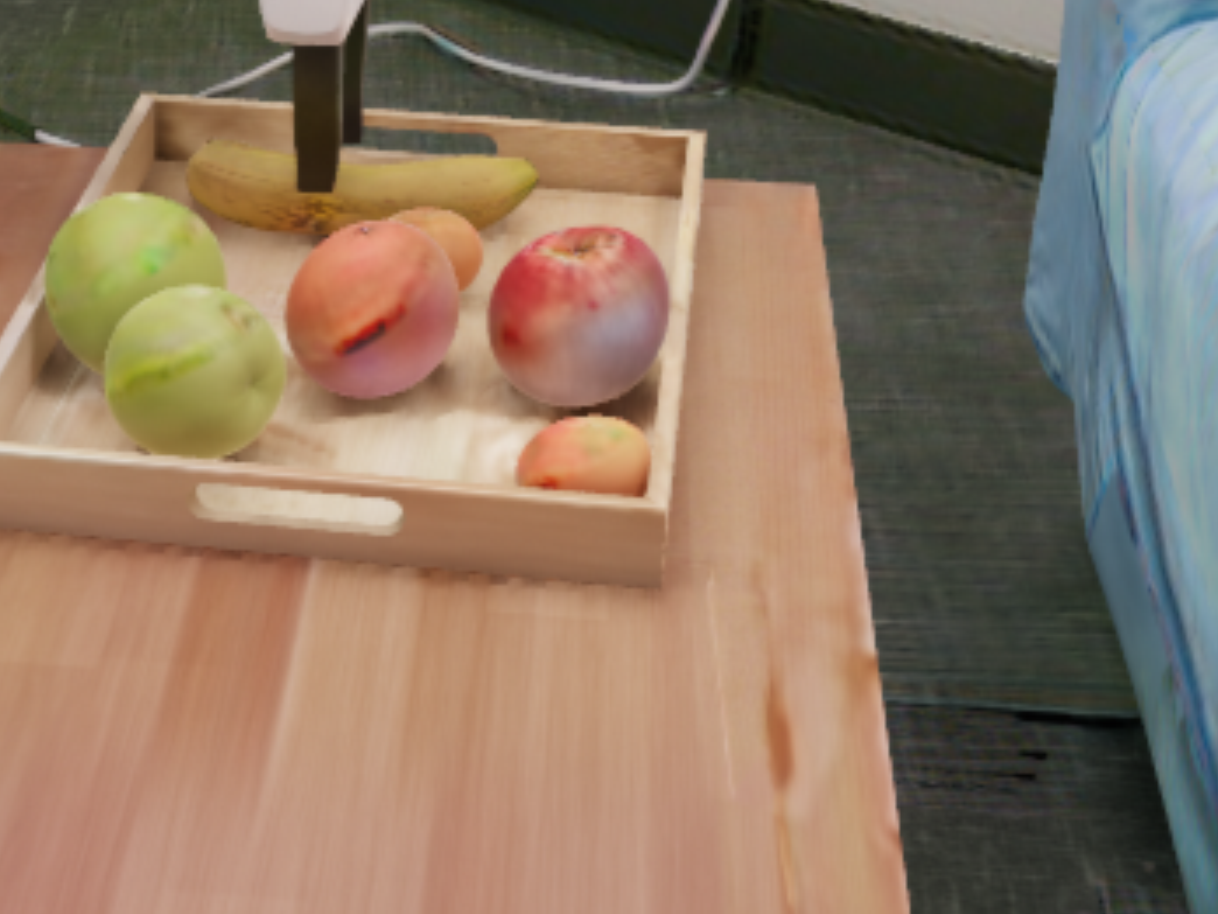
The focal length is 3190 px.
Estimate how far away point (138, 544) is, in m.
1.275
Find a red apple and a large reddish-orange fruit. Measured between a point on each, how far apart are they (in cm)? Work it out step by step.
Red apple: pixel (586, 309), depth ≈ 134.3 cm
Large reddish-orange fruit: pixel (362, 316), depth ≈ 135.5 cm
Gap across the image ≈ 9.4 cm
Depth gap = 135.5 - 134.3 = 1.2 cm
Distance = √(gap across the image² + depth gap²) = √(9.4² + 1.2²) = 9.5 cm
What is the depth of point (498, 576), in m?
1.253
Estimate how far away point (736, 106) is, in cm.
312.8
